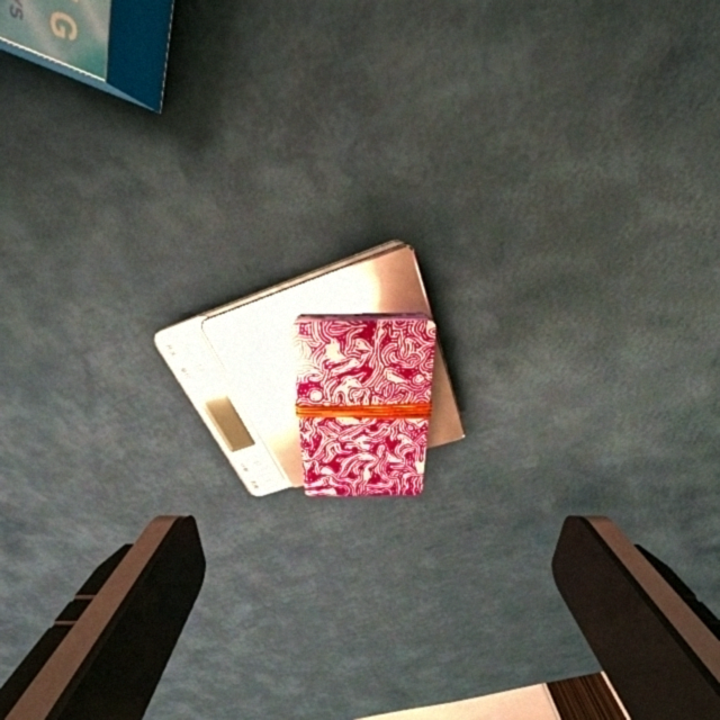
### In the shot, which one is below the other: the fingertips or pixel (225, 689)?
pixel (225, 689)

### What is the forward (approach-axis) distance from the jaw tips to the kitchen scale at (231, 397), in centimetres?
8.1 centimetres

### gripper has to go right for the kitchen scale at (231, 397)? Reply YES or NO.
NO

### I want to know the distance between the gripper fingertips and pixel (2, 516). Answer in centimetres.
27.5 centimetres

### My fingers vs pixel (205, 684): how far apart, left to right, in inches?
5.6 inches to the left

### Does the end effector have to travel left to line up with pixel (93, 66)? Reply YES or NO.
YES

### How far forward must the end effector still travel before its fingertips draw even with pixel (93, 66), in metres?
0.063 metres

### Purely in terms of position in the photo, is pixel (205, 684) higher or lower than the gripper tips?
lower

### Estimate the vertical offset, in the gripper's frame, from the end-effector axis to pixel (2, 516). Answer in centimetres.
10.2 centimetres down

